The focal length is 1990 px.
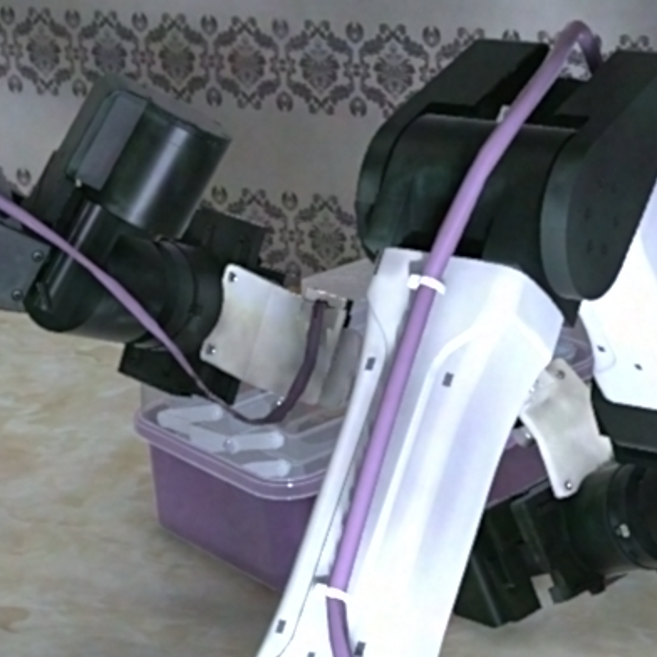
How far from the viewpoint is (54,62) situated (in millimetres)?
1558

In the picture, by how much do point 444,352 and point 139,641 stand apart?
0.440m

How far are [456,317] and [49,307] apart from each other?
1.009 feet

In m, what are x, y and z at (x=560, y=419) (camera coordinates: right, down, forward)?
(0.126, 0.050, 1.084)

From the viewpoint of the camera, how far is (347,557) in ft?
2.292

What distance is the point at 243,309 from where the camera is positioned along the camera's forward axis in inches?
40.72

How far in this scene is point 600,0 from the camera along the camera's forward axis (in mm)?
1354

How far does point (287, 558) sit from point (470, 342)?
435mm

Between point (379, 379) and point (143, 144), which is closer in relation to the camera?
point (379, 379)

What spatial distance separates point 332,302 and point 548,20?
0.451m

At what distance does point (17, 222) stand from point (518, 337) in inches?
12.06

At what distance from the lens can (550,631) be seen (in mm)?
1089

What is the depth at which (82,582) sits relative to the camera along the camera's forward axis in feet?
3.834

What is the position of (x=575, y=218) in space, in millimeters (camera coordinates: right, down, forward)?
(90, -40, 726)

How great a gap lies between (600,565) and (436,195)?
380 millimetres

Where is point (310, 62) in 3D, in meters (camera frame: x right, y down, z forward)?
(-0.013, -0.196, 1.464)

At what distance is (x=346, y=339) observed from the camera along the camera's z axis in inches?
40.48

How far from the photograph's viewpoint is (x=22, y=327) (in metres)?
1.564

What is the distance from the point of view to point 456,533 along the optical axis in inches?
28.56
